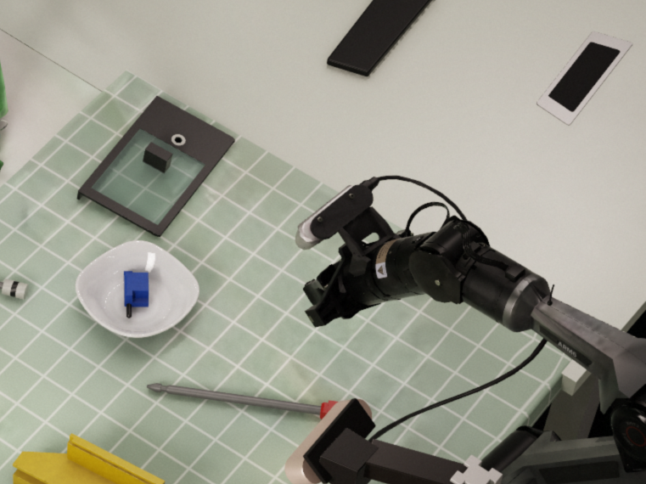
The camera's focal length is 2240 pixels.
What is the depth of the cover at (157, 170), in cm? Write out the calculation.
Actual size ≈ 11.3 cm
Edges: (119, 140), (191, 196)
Size in pixels = sqrt((191 - 119)^2 + (196 - 140)^2) = 91 px
Distance from the camera = focal length * actual size / size in pixels = 2240 * 11.3 / 91 = 278.2 cm
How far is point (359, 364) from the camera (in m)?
2.49
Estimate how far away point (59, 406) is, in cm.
242.7
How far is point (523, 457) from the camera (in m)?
2.20
